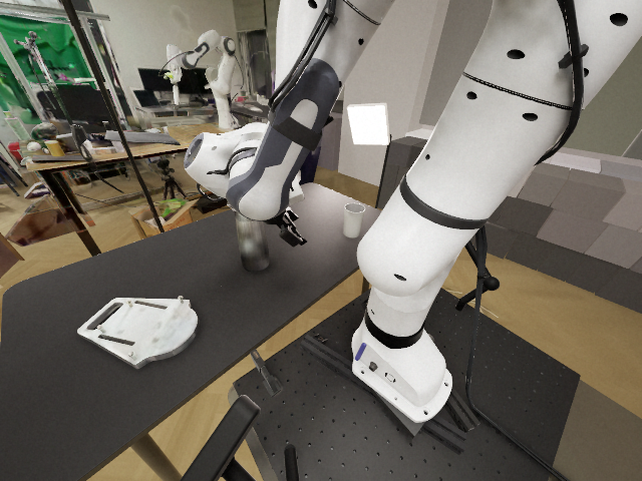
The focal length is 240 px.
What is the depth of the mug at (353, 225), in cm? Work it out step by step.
Actual size ≈ 14.5 cm
Edges: (353, 238), (354, 203)
Apparent size = √((354 - 353)² + (238 - 203)²) = 35 px
Depth = focal length · actual size / apparent size = 240 · 14.5 / 35 = 99.4 cm
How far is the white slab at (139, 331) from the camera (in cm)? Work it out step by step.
Actual size ≈ 28.0 cm
Edges: (79, 334), (198, 330)
Apparent size = √((198 - 79)² + (334 - 330)²) = 119 px
Depth = focal length · actual size / apparent size = 240 · 28.0 / 119 = 56.5 cm
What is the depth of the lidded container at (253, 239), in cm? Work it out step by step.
Actual size ≈ 9.0 cm
Edges: (237, 242), (266, 238)
Apparent size = √((266 - 237)² + (242 - 238)²) = 29 px
Depth = focal length · actual size / apparent size = 240 · 9.0 / 29 = 74.5 cm
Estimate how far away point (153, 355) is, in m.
0.546
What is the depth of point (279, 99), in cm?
25.6
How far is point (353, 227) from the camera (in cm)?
96.1
